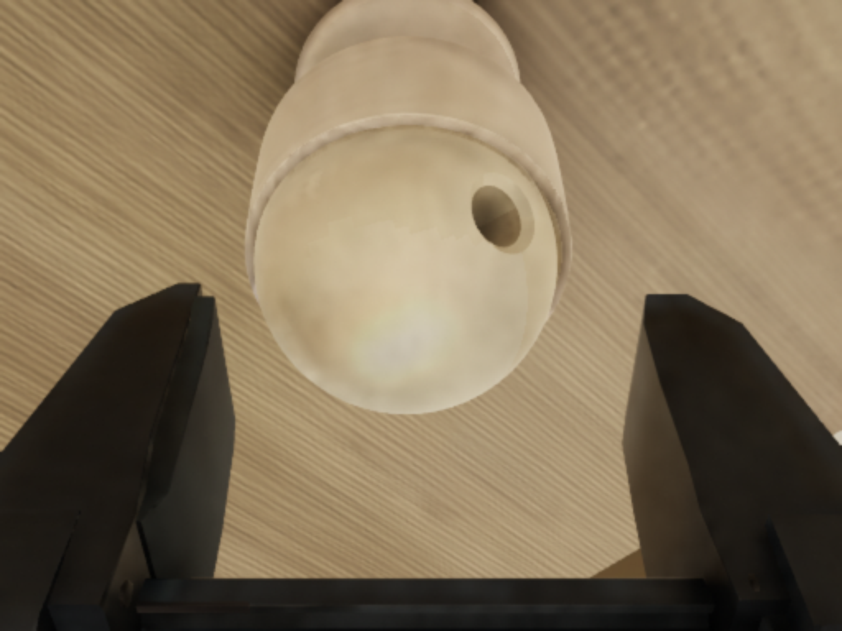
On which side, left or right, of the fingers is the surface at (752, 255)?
right

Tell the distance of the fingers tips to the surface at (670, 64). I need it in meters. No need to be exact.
0.09 m

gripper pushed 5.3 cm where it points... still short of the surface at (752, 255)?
yes

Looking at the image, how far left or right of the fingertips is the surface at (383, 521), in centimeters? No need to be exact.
1 cm left

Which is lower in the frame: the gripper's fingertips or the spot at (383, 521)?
the spot at (383, 521)

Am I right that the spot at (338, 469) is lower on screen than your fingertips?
yes

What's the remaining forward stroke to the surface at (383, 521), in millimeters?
77 mm

